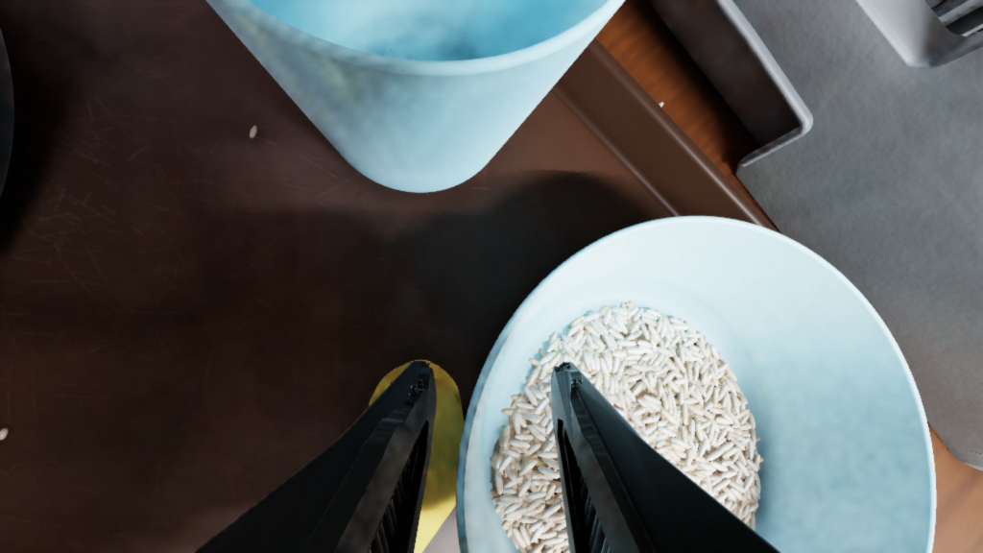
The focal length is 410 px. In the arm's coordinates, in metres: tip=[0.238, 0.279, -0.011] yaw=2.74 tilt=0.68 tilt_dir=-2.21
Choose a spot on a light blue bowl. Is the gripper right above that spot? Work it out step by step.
Light blue bowl: pixel (837, 453)
Spot straight below the gripper: (491, 375)
Gap right in the image ~ 0.102 m
Gap up in the image ~ -0.022 m
Image right, in the arm's axes = (cos(yaw), sin(yaw)) = (cos(2.74), sin(2.74)) = (-0.920, 0.391)
Image up, in the arm's axes = (-sin(yaw), cos(yaw)) = (-0.391, -0.920)
Move = gap right * image right + gap up * image up = 0.102 * (-0.920, 0.391) + (-0.022) * (-0.391, -0.920) = (-0.085, 0.060) m
New position = tip + move = (0.238, 0.279) + (-0.085, 0.060) = (0.153, 0.339) m
Length of the move = sqrt((-0.085)**2 + 0.060**2) = 0.104 m
Lined up (within 0.02 m)? 0.104 >= 0.02, so no
